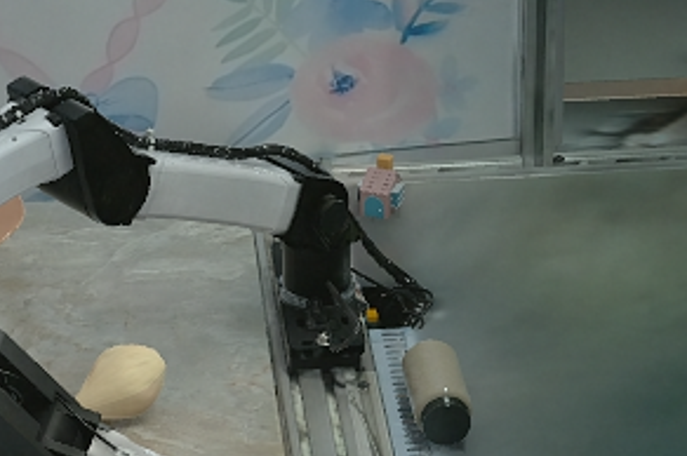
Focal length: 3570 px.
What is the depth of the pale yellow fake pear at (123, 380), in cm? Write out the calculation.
Real size ≈ 6.2 cm
Edges: (94, 364), (156, 399)
Size in pixels = √((156 − 94)² + (399 − 364)²) = 71 px
Distance = focal length × real size / size in pixels = 3570 × 6.2 / 71 = 311.7 cm
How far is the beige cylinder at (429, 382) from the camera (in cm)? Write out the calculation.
Real size ≈ 5.2 cm
Edges: (407, 389), (463, 373)
Size in pixels = √((463 − 407)² + (389 − 373)²) = 58 px
Distance = focal length × real size / size in pixels = 3570 × 5.2 / 58 = 320.1 cm
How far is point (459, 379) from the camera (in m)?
3.112
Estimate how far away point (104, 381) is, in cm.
312.5
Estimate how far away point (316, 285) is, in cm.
324.3
